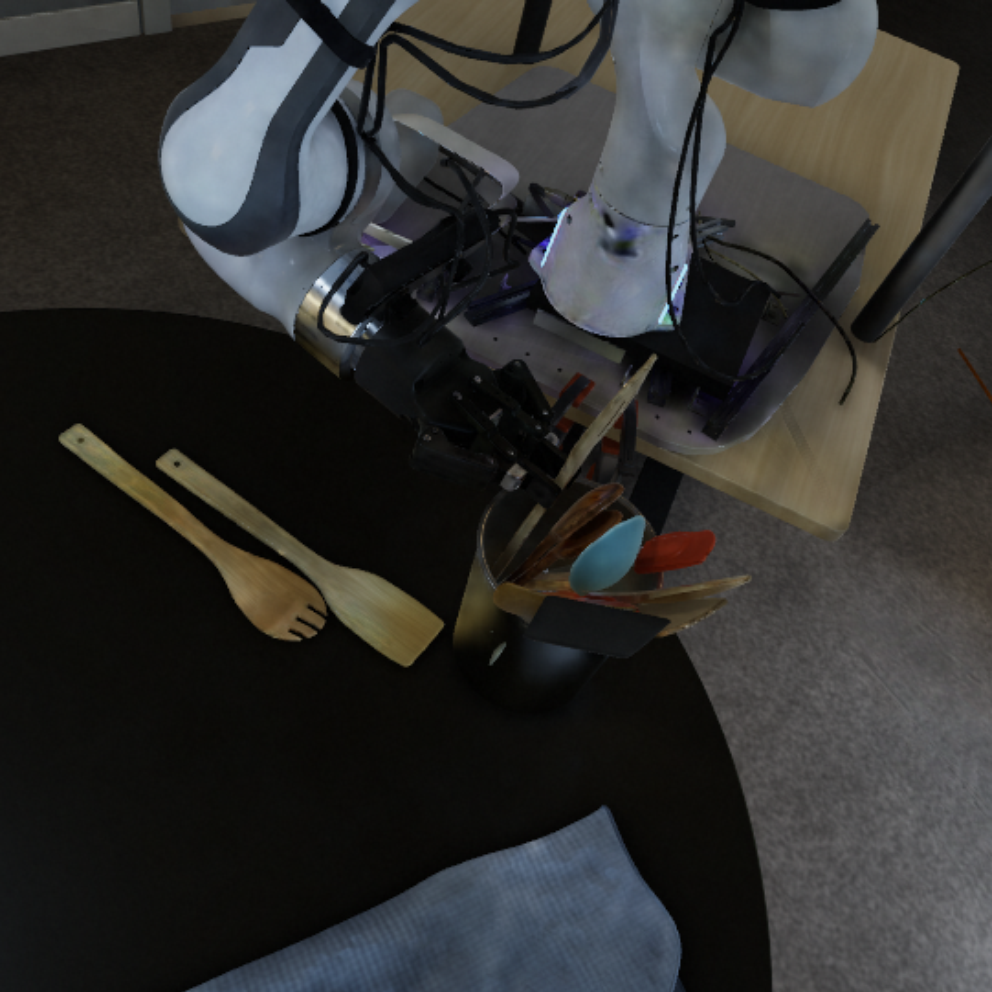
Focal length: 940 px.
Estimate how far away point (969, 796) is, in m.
1.70
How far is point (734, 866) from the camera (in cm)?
75.6
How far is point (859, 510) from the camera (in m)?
2.04
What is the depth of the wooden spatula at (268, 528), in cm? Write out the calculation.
True size ≈ 29.8 cm
Edge pixels: (167, 452), (425, 647)
Apparent size = √((425 - 167)² + (647 - 452)²) = 323 px
Depth = focal length · true size / apparent size = 940 · 29.8 / 323 = 86.7 cm
